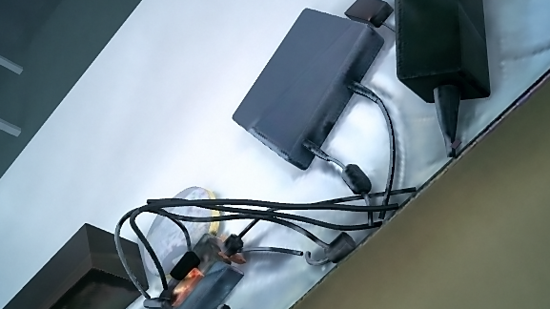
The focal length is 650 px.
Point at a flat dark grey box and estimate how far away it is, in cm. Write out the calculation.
Location: (331, 53)
Opposite edges: (266, 146), (351, 20)
Size in the image = √((351 − 266)² + (146 − 20)²) = 152 px
Physical size ≈ 14.7 cm
Distance = focal length × physical size ÷ size in the image = 650 × 14.7 ÷ 152 = 62.9 cm
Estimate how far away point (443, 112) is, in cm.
49.9
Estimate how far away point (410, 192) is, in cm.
51.8
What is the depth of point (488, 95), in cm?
50.4
